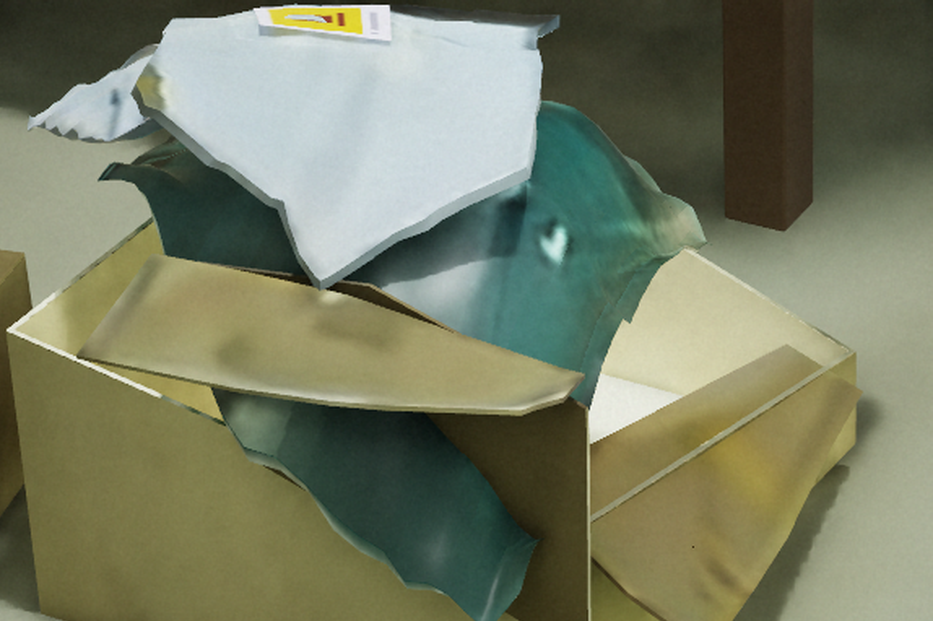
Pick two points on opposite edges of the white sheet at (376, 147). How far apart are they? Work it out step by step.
True span: about 20.3 cm
Endpoints: (187, 147), (535, 147)
Span in pixels = 535 - 187 = 348 px
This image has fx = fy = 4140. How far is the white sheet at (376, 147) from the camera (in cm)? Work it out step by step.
Depth = focal length * true span / span in pixels = 4140 * 20.3 / 348 = 241.5 cm
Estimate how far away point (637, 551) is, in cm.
244.8
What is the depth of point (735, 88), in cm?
295.6
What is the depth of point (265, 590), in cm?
252.2
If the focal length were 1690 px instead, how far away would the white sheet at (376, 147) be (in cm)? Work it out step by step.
Depth = focal length * true span / span in pixels = 1690 * 20.3 / 348 = 98.6 cm
